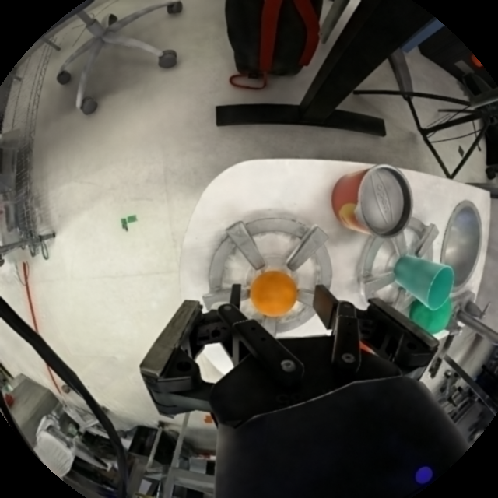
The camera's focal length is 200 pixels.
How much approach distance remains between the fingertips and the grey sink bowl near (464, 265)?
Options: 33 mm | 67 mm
67 mm
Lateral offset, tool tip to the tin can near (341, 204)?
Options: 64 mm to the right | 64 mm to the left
64 mm to the right
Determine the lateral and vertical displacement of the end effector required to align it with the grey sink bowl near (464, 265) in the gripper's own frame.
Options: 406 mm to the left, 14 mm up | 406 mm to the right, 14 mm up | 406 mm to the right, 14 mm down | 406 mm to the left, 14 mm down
406 mm to the right, 14 mm down
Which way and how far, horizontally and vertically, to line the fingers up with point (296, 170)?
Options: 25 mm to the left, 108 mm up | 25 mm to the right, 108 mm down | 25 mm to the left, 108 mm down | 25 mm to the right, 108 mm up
25 mm to the right, 108 mm up
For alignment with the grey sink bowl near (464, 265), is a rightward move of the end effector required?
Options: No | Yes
Yes
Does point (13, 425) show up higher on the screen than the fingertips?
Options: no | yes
no
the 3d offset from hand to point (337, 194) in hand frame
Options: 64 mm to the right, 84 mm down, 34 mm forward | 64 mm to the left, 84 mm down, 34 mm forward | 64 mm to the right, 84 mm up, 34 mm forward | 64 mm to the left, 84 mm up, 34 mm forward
64 mm to the right, 84 mm up, 34 mm forward
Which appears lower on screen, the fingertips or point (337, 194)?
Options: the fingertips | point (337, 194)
the fingertips
